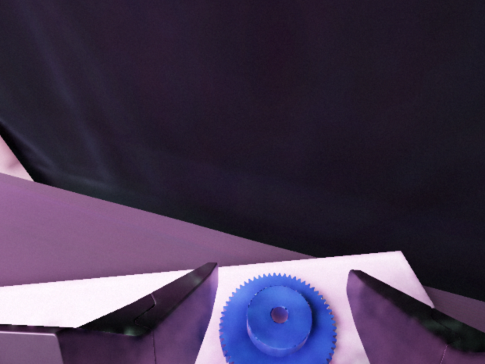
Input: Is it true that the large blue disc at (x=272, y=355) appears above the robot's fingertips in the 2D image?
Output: Nope.
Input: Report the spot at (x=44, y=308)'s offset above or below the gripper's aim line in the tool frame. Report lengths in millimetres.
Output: down 38
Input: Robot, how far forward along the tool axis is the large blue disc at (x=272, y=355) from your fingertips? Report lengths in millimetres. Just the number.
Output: 6
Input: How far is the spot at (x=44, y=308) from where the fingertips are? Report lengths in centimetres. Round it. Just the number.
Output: 14
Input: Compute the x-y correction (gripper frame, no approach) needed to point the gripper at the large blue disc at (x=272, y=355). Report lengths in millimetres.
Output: left 4; down 46
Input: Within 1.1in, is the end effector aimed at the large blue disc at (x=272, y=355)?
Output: Nope.
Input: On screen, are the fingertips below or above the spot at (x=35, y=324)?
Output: Above.
